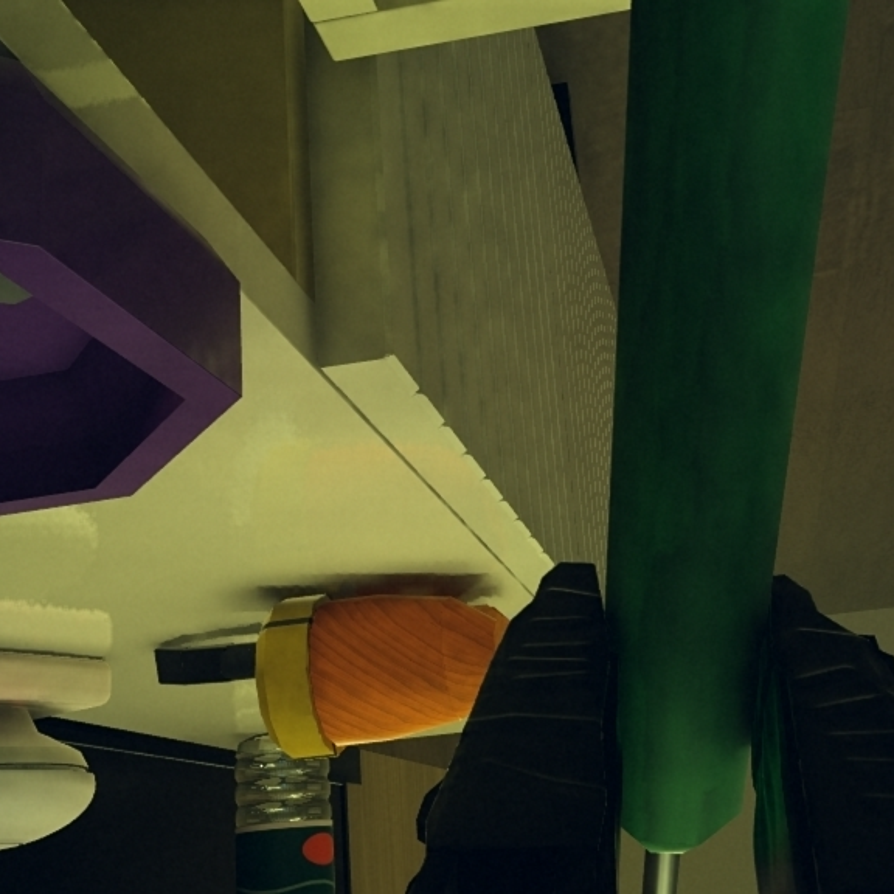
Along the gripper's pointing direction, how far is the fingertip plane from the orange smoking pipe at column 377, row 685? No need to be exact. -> The orange smoking pipe at column 377, row 685 is 25 cm ahead.
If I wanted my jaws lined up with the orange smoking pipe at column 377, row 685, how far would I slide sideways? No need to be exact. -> 8 cm to the left.
